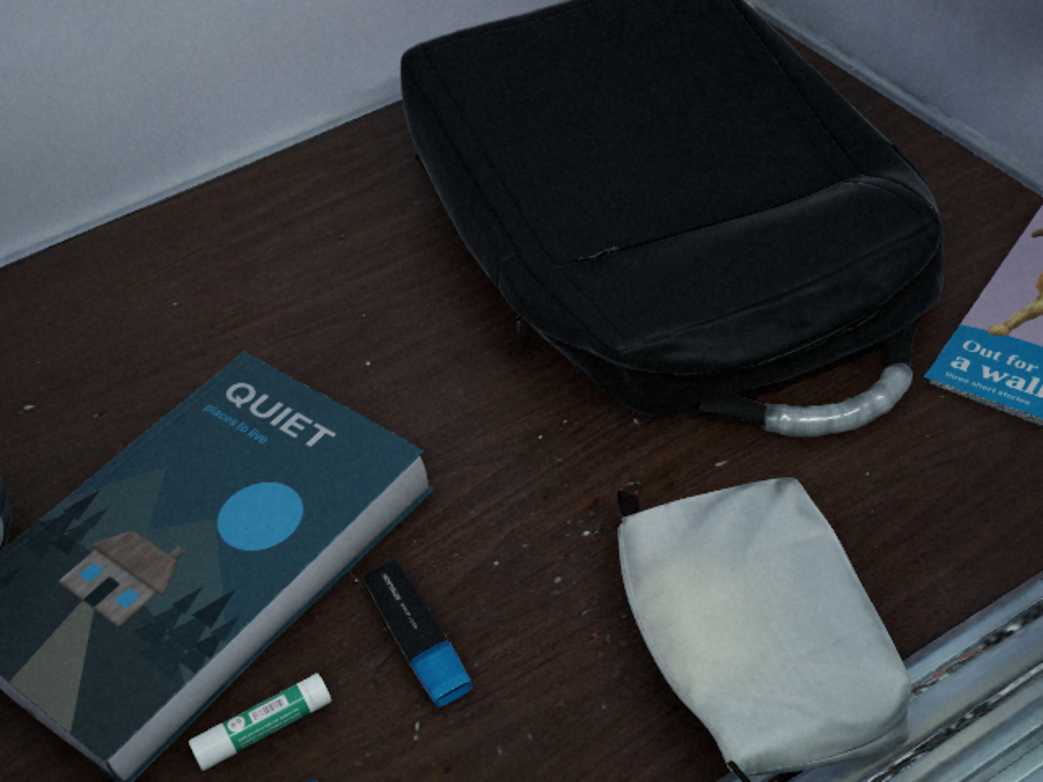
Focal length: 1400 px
Q1. Which is closer to where the photo was taken from, the hardcover book located at (196, 499) or the white pouch?
A1. The white pouch

Q2. The white pouch located at (787, 654) to the hardcover book located at (196, 499), how far in centimeters?
A2. Around 38.9 cm

Q3. Let's figure out how wide the black highlighter located at (414, 611) is. (in centimeters)
A3. Around 2.6 cm

